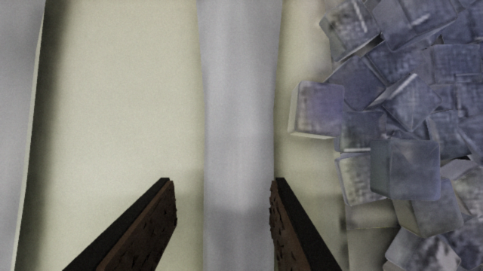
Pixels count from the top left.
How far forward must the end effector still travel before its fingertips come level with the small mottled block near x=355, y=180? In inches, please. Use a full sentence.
Only counting the approach direction, the small mottled block near x=355, y=180 is forward of the fingertip plane by 0.8 in.
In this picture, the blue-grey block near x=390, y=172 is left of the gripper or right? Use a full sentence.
For alignment with the blue-grey block near x=390, y=172, the direction of travel is right.
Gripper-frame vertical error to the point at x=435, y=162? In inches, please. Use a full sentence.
The TCP, moving up or down in the end effector's frame to center on the point at x=435, y=162, needs to go 0.6 in up.
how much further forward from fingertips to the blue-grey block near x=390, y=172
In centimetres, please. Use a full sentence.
Depth-wise, along the approach, the blue-grey block near x=390, y=172 lies in front of the fingers by 0.9 cm.
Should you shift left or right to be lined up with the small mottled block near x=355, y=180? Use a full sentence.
Compared with the jaws, the small mottled block near x=355, y=180 is off to the right.
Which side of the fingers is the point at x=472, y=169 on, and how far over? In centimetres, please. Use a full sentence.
Taken left-right from the claw, the point at x=472, y=169 is located 14.7 cm to the right.
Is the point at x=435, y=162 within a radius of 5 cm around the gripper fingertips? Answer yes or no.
No.
